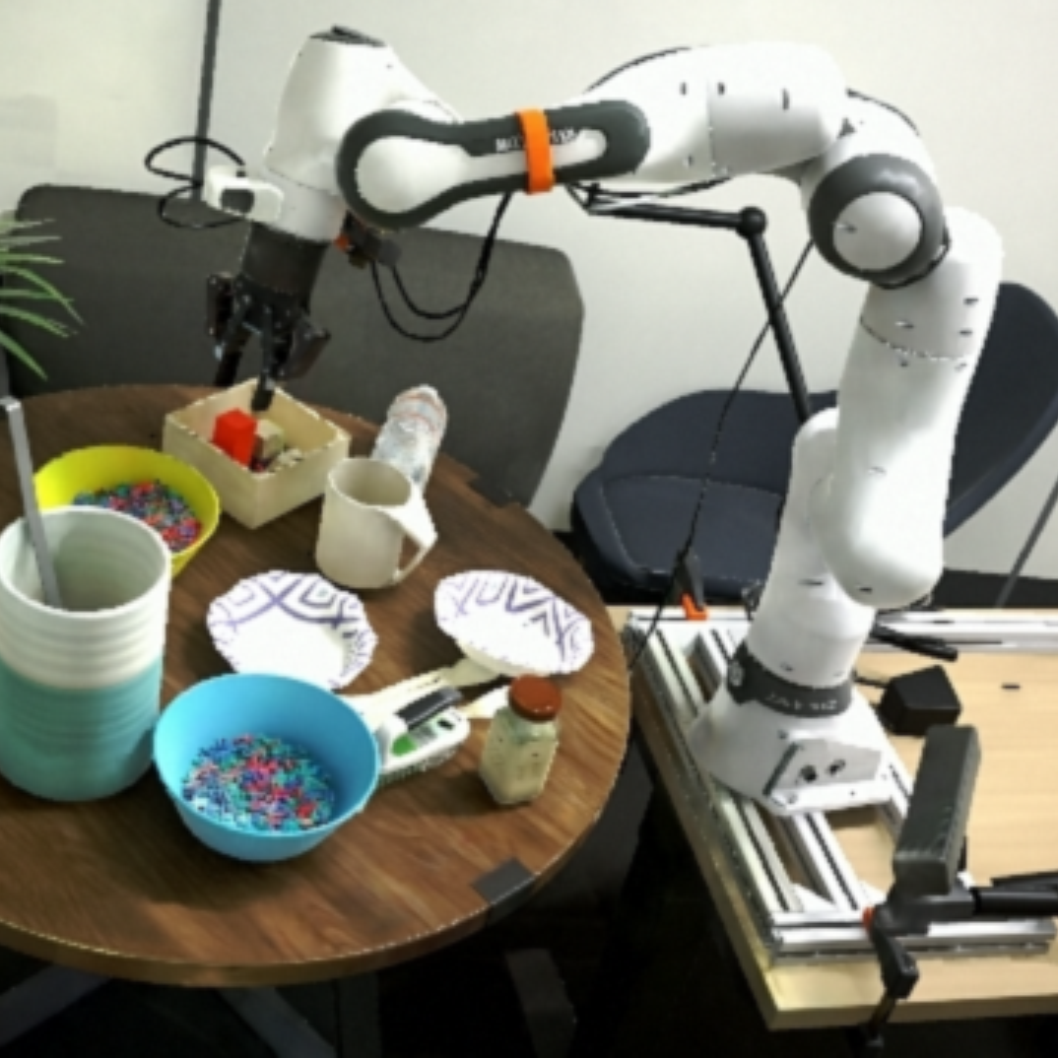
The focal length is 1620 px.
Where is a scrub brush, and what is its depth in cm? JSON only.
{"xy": [412, 740], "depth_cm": 134.3}
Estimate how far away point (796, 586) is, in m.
1.614
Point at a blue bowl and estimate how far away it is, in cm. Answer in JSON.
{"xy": [243, 695], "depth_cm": 132.1}
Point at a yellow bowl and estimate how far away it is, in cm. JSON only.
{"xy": [99, 468], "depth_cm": 153.9}
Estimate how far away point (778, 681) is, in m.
1.643
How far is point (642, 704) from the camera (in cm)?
187.8
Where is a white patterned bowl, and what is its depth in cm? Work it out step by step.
Location: (489, 630)
Edges: (434, 605), (593, 645)
Apparent size = √((593 − 434)² + (645 − 605)²) = 164 px
Physical size ≈ 15.0 cm
Depth = focal length × physical size / apparent size = 1620 × 15.0 / 164 = 148.2 cm
